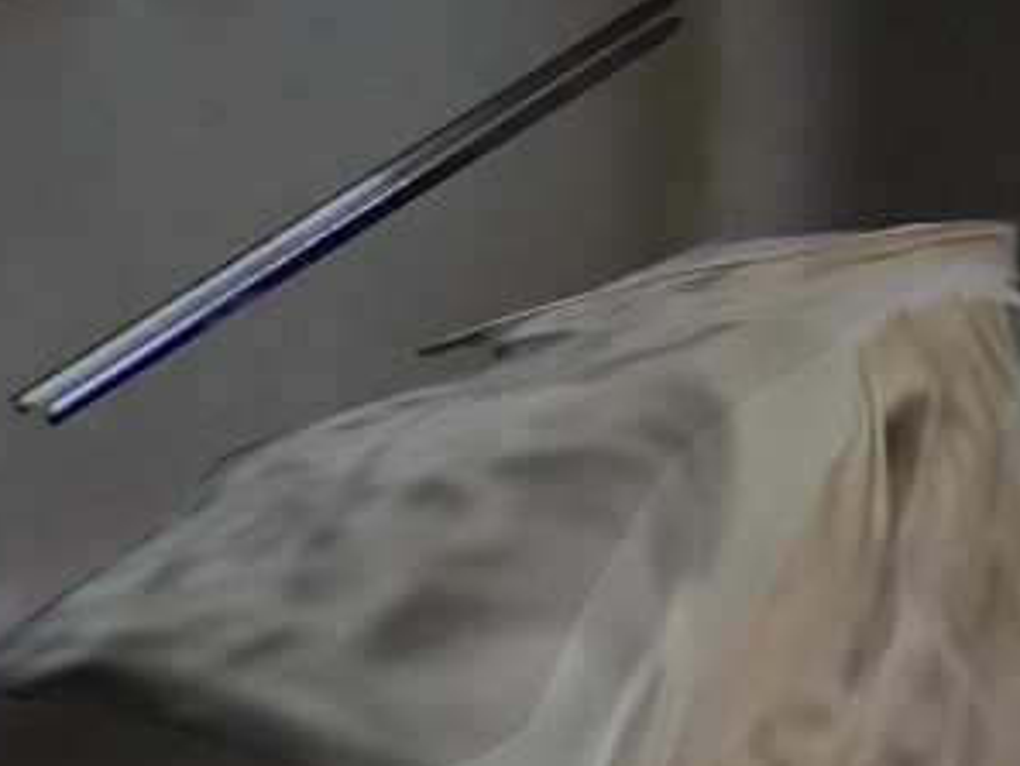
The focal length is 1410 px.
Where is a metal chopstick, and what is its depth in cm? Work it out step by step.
Pixel: (489, 135)
Opposite edges: (47, 418), (682, 18)
Apparent size = √((682 - 47)² + (418 - 18)²) = 750 px
Real size ≈ 20.5 cm
Depth = focal length × real size / apparent size = 1410 × 20.5 / 750 = 38.5 cm
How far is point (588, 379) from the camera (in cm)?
14.0
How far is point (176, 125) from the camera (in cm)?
38.0
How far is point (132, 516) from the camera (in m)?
0.39
